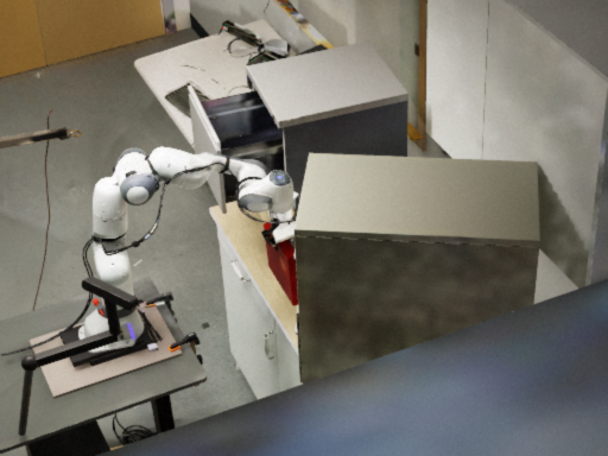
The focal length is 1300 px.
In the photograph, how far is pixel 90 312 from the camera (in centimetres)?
465.2

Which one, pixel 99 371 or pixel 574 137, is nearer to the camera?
pixel 574 137

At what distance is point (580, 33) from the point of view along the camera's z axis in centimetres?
368.4

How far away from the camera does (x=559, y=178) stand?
3867 millimetres

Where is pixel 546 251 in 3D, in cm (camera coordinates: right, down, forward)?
(76.2, 7.3, 408.0)

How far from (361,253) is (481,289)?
369mm

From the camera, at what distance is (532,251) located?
12.105 ft

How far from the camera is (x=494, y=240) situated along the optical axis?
3681mm

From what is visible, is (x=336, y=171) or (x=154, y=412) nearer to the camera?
(x=336, y=171)

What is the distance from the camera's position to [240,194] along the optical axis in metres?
4.216

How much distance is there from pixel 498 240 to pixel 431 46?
38.20 inches

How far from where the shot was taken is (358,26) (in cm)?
564.5

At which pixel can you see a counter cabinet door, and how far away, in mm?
(253, 339), 5123 mm

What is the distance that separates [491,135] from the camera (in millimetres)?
4191

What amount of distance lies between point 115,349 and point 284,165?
857mm

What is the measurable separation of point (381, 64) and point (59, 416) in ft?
5.389

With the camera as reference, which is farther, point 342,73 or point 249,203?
point 342,73

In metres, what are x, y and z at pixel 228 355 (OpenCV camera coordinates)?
(-0.332, 0.562, 5.721)
